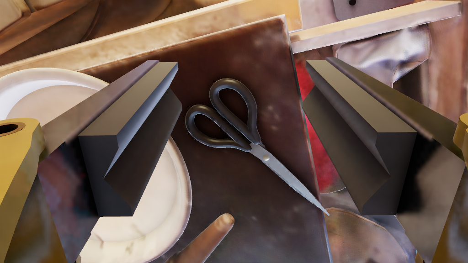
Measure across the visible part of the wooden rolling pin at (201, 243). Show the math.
Actual size ≈ 2.4 cm
Opposite edges: (196, 237), (210, 254)
Size in pixels = √((210 - 196)² + (254 - 237)²) = 22 px
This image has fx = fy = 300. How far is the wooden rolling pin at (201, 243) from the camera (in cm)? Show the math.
Depth = focal length · actual size / size in pixels = 300 · 2.4 / 22 = 32.7 cm
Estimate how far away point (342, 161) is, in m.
0.080
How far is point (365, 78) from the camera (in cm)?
9.0
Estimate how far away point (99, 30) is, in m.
0.518
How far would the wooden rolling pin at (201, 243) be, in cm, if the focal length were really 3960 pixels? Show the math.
Depth = focal length · actual size / size in pixels = 3960 · 2.4 / 22 = 432.0 cm
